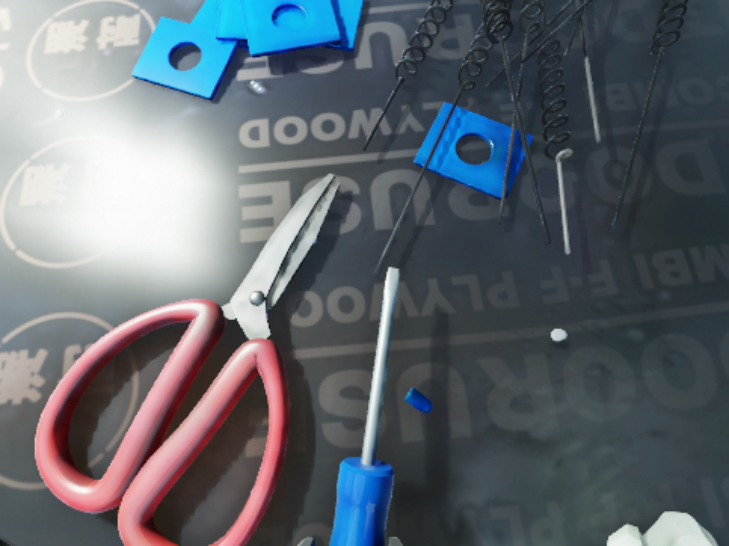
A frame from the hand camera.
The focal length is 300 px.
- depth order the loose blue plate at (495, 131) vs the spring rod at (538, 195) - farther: the loose blue plate
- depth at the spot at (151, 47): 15.8 centimeters
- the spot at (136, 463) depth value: 9.4 centimeters
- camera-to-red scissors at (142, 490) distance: 9.0 centimeters
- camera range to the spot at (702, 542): 7.3 centimeters
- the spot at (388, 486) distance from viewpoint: 7.8 centimeters
